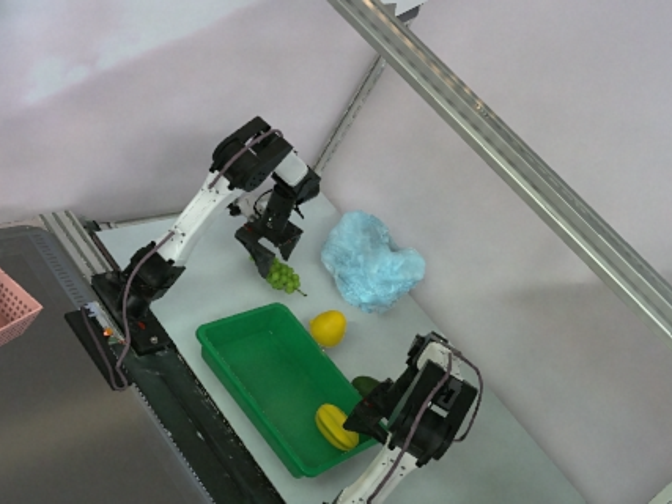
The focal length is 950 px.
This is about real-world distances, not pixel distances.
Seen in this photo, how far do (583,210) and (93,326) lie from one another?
1.193 metres

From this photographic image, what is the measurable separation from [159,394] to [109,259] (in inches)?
14.66

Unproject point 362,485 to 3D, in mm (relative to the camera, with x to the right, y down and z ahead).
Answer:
(43, 372, 1507)

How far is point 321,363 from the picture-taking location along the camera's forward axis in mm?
1988

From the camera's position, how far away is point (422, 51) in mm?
946

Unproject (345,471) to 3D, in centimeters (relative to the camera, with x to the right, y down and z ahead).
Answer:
(1.9, 43.3, 187.2)

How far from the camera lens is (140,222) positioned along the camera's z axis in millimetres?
2207

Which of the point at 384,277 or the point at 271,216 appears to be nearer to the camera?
the point at 271,216

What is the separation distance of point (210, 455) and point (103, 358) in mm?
268

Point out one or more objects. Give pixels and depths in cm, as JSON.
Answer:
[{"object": "green grapes", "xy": [284, 277], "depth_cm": 212.2}, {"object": "smooth yellow fruit", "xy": [331, 320], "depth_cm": 207.0}, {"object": "green tray", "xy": [293, 383], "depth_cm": 197.8}, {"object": "blue plastic bag", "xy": [353, 249], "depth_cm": 230.6}]

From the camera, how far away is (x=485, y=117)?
0.889 metres

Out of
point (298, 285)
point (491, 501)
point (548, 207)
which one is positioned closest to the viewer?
point (548, 207)

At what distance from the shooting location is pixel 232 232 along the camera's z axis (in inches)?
88.86

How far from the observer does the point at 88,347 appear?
1771mm

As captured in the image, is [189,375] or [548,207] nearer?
[548,207]

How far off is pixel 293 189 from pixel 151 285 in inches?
14.65

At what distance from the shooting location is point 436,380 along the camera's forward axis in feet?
4.725

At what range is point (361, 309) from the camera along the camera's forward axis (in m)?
2.272
